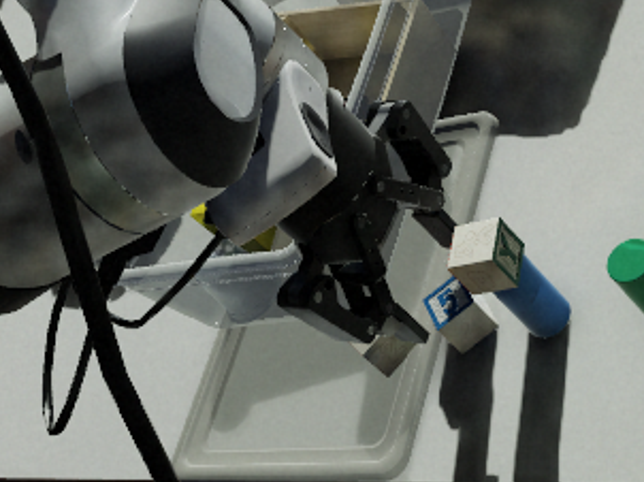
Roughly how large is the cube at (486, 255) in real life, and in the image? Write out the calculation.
True size ≈ 4.2 cm
Opposite edges: (486, 219), (486, 291)
Apparent size = 291 − 219 = 72 px
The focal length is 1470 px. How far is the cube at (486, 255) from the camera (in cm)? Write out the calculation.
Depth = focal length × true size ÷ apparent size = 1470 × 4.2 ÷ 72 = 85.8 cm
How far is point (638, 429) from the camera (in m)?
0.805
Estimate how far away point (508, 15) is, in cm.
109.2
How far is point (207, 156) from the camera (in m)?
0.628
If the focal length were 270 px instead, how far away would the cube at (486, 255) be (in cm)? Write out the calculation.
Depth = focal length × true size ÷ apparent size = 270 × 4.2 ÷ 72 = 15.8 cm
